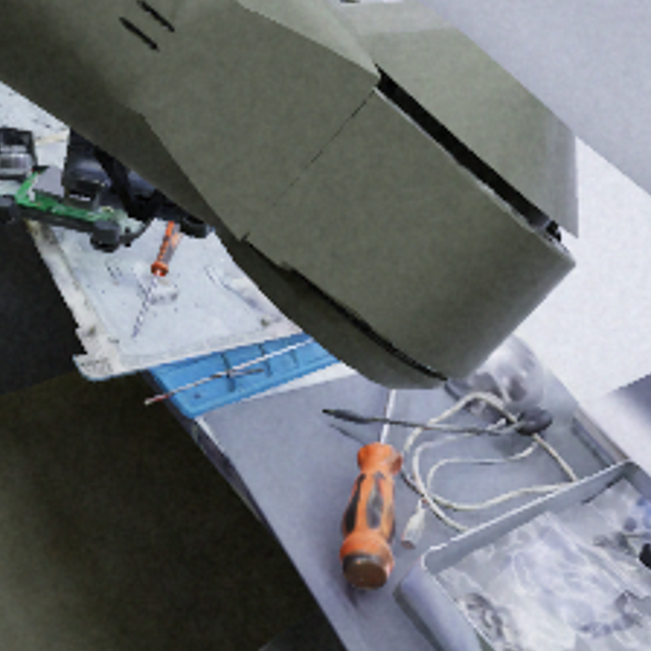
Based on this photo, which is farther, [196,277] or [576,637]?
[196,277]

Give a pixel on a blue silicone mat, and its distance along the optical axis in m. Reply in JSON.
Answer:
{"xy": [228, 387], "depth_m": 0.982}

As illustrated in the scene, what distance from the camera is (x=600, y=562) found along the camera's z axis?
89.7 cm

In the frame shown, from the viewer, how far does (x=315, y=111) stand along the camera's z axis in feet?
1.236

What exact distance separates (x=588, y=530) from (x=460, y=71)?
592 millimetres

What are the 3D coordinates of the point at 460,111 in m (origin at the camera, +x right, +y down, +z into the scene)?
(0.041, -0.065, 0.396)

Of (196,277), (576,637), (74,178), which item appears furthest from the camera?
(196,277)

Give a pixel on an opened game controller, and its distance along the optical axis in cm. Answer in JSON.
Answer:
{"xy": [13, 190], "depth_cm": 105.2}

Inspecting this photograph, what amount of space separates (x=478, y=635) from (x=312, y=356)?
0.948ft

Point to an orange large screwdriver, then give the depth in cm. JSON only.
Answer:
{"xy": [373, 544], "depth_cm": 85.7}

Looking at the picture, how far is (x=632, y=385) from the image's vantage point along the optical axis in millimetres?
1071

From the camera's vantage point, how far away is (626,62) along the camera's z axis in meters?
1.290

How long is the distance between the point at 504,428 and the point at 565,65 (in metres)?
0.511

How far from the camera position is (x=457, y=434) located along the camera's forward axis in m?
1.006

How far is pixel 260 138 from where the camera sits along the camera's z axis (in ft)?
1.240

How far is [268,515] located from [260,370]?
0.136 m

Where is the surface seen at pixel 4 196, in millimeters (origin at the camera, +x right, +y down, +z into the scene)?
(-255, -103, 1026)

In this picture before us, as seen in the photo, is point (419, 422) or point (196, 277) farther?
point (196, 277)

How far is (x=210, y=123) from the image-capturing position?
0.375 m

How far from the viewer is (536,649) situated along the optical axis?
84.1 centimetres
